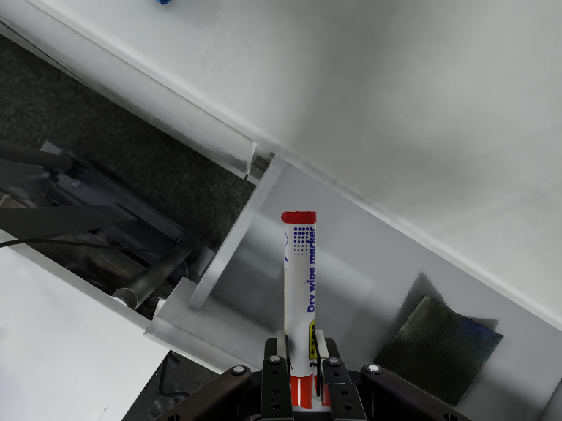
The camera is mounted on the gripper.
does the spot at pixel (301, 276) exceed 40 centimetres in distance from the camera
Answer: no
What is the distance between the camera and the spot at pixel (408, 273)?
Answer: The spot at pixel (408, 273) sits about 45.3 centimetres away.
How much distance separates the camera from the spot at pixel (47, 319)?
Answer: It's roughly 35.5 centimetres from the lens.
Please give distance of the spot at pixel (301, 276) from the spot at pixel (19, 284).
Answer: Close to 33.7 centimetres.
Say the depth of the spot at pixel (470, 299).
Answer: Roughly 46.7 centimetres from the viewpoint.
Checking: how far is the spot at pixel (77, 186) from my camera right now?
Answer: I'd estimate 99.9 centimetres.
Could you figure out which of the spot at pixel (5, 135) and the spot at pixel (19, 284) is farther away?
Answer: Probably the spot at pixel (5, 135).
